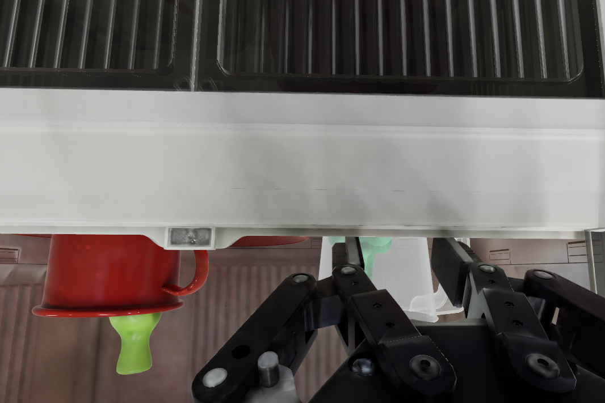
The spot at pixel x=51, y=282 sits 214 mm from the gripper's fingertips.
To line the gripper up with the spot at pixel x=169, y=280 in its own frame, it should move 151 mm to the left and 49 mm down.
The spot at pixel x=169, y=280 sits 167 mm from the gripper's fingertips.
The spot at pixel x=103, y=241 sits 182 mm from the gripper's fingertips.
